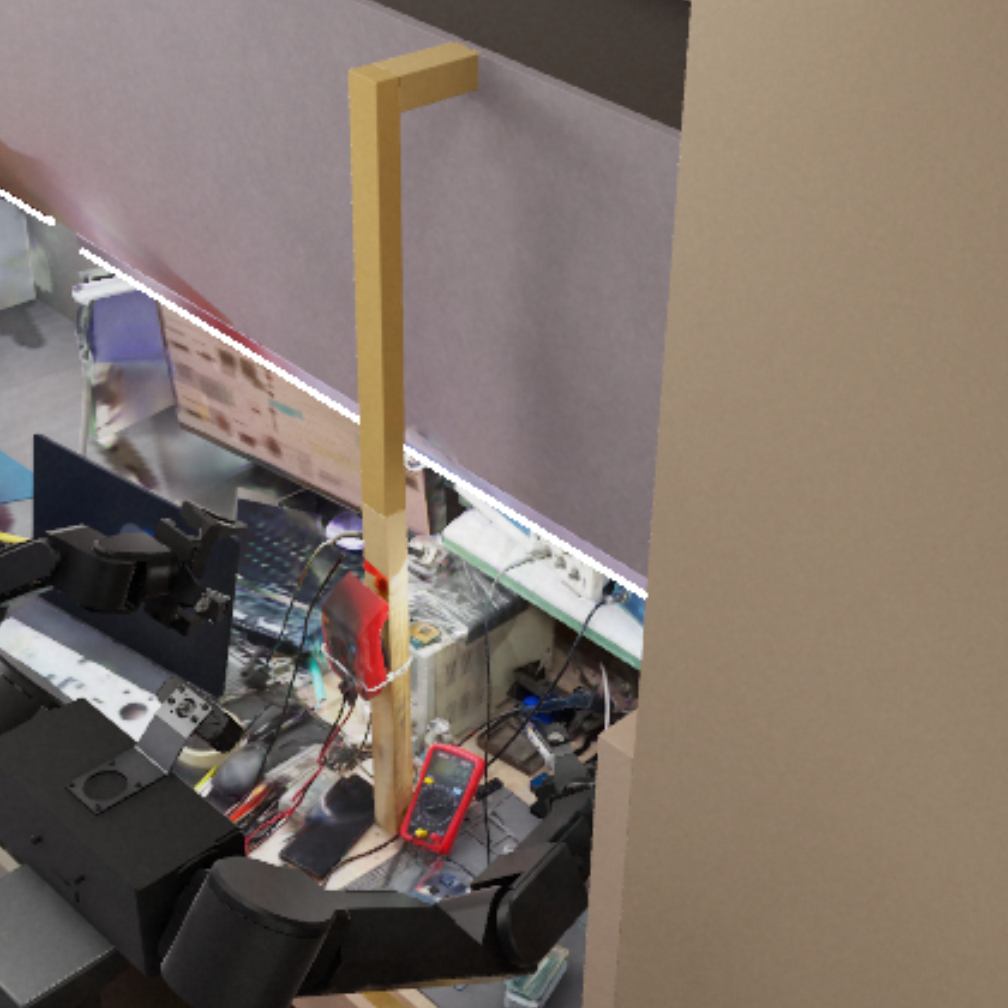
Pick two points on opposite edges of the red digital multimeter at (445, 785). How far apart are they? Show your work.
Real span ≈ 13.2 cm
Edges: (420, 845), (461, 749)
Span in the image = √((461 − 420)² + (845 − 749)²) = 104 px
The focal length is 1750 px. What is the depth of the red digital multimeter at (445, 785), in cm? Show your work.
Depth = focal length × real span ÷ span in the image = 1750 × 13.2 ÷ 104 = 222.1 cm
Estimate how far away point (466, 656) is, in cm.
240.4
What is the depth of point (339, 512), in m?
2.812
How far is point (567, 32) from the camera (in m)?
1.911
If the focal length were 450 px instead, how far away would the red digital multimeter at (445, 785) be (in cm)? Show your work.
Depth = focal length × real span ÷ span in the image = 450 × 13.2 ÷ 104 = 57.1 cm
